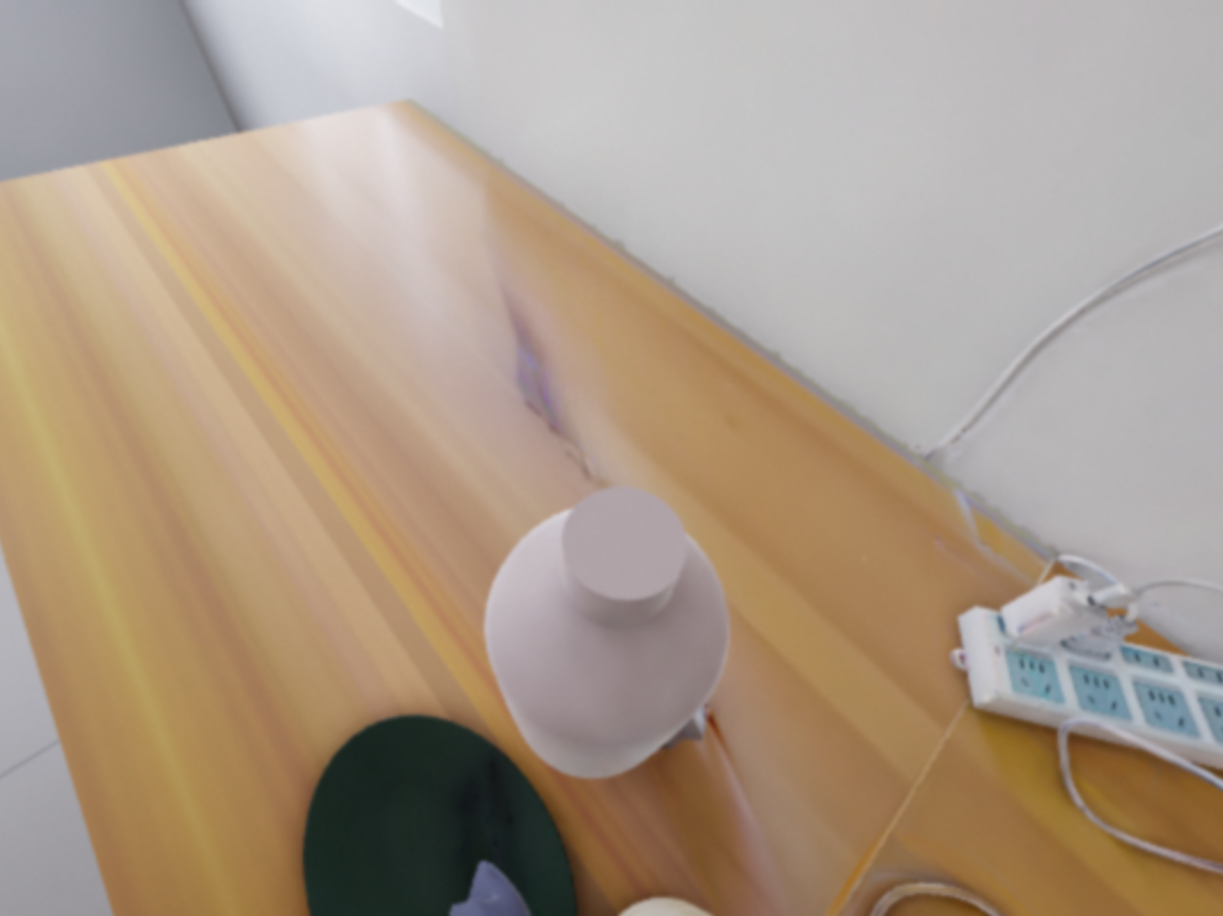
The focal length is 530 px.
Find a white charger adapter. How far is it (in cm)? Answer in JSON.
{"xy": [1052, 609], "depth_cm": 33.0}
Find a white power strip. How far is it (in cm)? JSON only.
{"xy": [1221, 731], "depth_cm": 33.9}
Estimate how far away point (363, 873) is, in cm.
27.3
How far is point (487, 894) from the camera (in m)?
0.24
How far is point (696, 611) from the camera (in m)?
0.17
